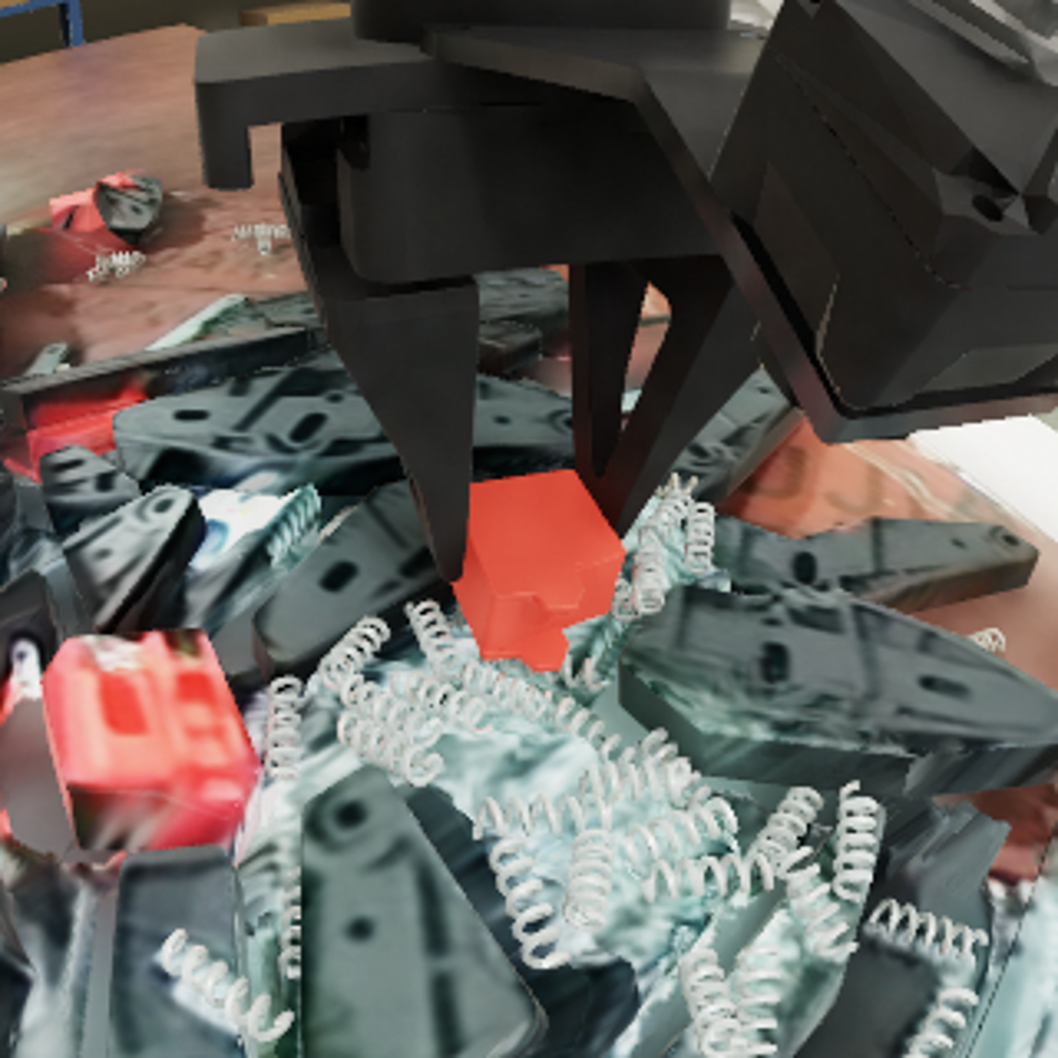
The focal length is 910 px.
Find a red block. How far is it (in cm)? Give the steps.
Location: (550, 553)
Opposite edges: (466, 552), (614, 582)
Apparent span = √((614 - 466)² + (582 - 552)²) = 151 px
Actual span ≈ 3.0 cm
Distance from the camera = focal length · actual span / apparent span = 910 · 3.0 / 151 = 18.1 cm
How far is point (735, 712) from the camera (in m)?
0.154
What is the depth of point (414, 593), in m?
0.183
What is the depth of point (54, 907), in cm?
12.8
